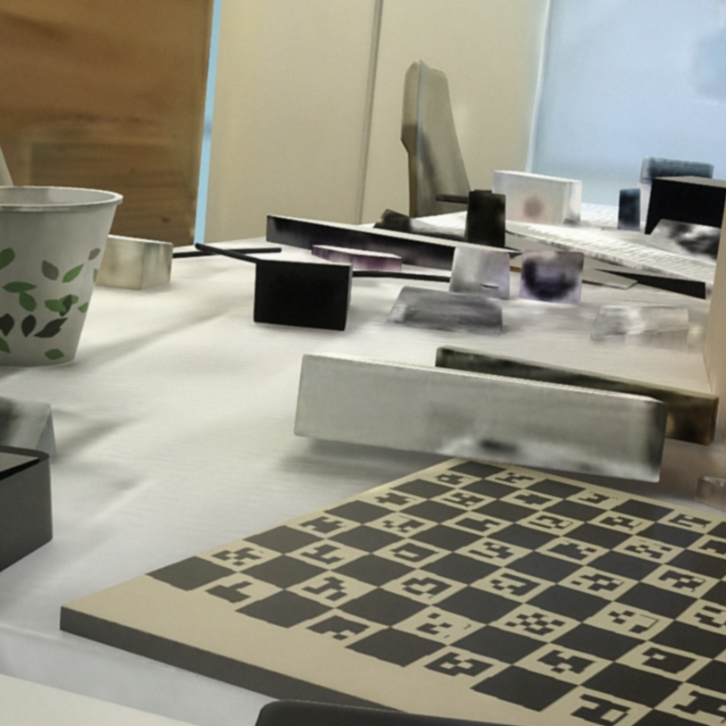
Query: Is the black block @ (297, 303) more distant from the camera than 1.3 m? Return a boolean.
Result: False
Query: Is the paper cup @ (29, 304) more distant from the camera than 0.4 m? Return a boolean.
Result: True
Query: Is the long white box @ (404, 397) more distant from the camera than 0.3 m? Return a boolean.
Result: True
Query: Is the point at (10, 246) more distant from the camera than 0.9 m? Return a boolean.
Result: False
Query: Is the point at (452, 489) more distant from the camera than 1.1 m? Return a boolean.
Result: False
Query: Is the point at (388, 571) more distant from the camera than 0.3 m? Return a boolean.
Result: True
